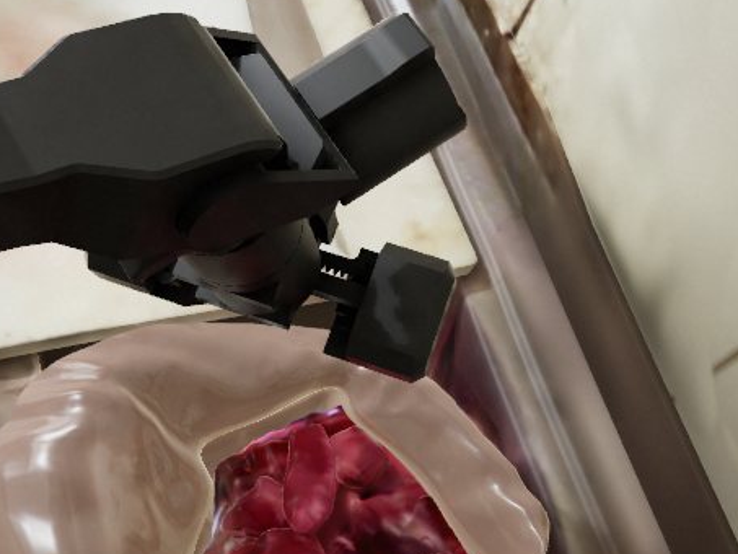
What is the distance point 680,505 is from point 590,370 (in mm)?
122

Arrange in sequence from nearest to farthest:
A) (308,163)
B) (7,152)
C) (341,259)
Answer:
(7,152)
(308,163)
(341,259)

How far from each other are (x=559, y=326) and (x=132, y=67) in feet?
1.688

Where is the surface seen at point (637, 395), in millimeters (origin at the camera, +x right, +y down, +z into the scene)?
(193, 85, 690)

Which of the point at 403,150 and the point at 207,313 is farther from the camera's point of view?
the point at 207,313

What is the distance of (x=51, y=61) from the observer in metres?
0.292

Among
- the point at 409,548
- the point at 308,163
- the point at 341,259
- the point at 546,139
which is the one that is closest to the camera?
the point at 308,163

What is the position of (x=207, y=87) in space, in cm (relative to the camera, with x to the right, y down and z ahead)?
(-5.2, -6.1, 30.6)

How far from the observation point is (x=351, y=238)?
721 mm

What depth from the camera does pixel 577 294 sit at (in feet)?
2.431

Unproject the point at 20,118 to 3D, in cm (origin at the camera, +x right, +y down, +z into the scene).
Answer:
(-10.2, -4.7, 27.8)

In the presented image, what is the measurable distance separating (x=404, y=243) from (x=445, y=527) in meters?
0.214

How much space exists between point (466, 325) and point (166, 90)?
479 millimetres

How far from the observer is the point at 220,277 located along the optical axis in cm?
40.1

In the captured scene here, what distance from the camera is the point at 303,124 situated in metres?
0.350

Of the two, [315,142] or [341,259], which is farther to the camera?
[341,259]

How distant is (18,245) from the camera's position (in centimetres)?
29.1

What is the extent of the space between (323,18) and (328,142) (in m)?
0.497

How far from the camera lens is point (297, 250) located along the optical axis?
16.47 inches

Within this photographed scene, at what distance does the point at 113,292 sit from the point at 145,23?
36.4 cm

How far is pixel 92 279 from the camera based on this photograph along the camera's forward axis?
64.8cm

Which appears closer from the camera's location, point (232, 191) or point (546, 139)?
point (232, 191)

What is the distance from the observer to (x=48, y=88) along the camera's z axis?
0.286 meters
